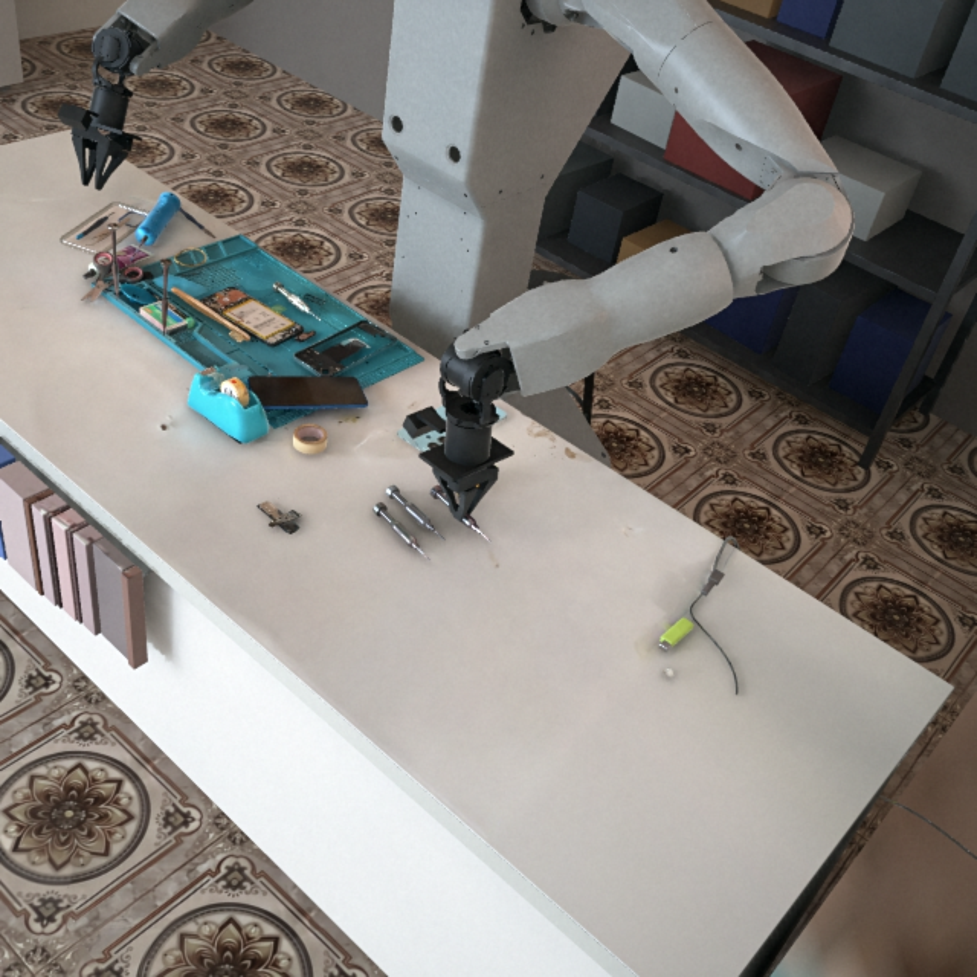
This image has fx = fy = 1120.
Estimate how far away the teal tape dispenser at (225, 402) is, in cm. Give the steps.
Real span ≈ 12.5 cm
Edges: (194, 378), (265, 433)
Span in pixels = √((265 − 194)² + (433 − 378)²) = 90 px
Distance = focal length × real span ÷ span in pixels = 1120 × 12.5 ÷ 90 = 155.6 cm
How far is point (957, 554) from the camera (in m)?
2.815
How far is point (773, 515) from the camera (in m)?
2.824
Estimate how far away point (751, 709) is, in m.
1.314
